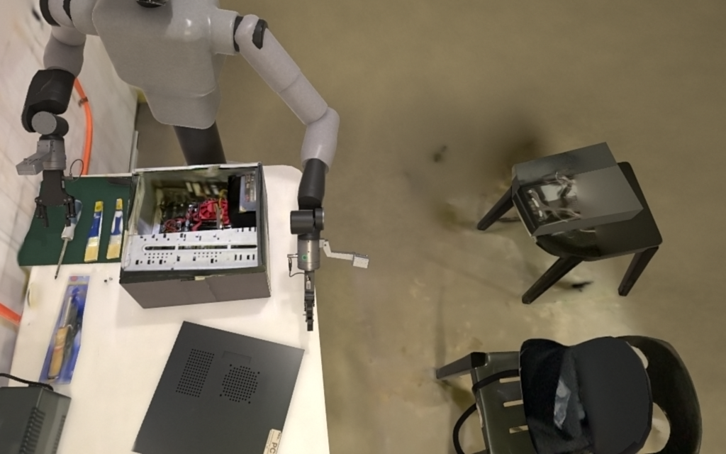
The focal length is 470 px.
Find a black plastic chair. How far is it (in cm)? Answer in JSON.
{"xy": [664, 391], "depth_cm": 131.5}
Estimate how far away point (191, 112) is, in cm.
130.7
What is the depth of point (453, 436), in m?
1.599
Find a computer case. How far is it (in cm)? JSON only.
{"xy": [223, 228], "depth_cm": 137.3}
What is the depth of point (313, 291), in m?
1.168
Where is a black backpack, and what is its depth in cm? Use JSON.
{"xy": [583, 404], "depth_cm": 139.7}
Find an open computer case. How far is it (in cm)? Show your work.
Pixel: (551, 203)
Endpoints: (515, 205), (626, 178)
Size in the image = √((626 − 515)² + (205 − 178)²) = 114 px
Actual size ≈ 49.0 cm
Distance from the camera = focal length × actual size / size in the image = 470 × 49.0 / 114 = 202.0 cm
